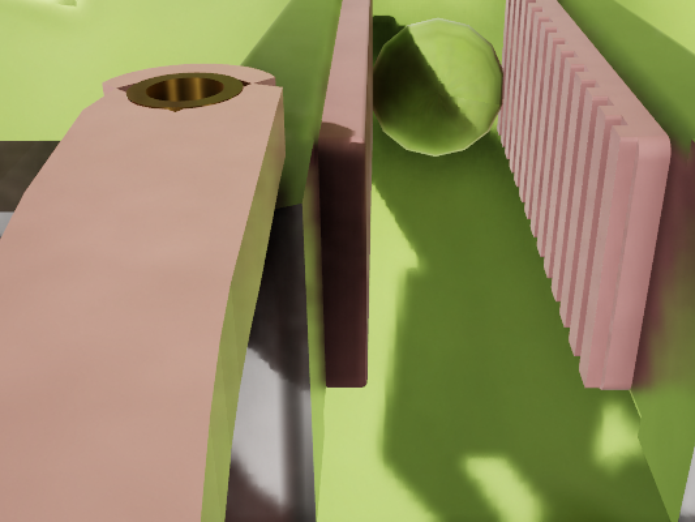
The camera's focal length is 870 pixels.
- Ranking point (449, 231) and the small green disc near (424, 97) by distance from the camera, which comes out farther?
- point (449, 231)
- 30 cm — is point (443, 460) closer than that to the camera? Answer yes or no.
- yes
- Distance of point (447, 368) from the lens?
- 13.2 cm
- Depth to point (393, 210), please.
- 12.6 cm
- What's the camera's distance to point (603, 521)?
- 13.8 cm
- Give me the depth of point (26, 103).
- 12.4 cm
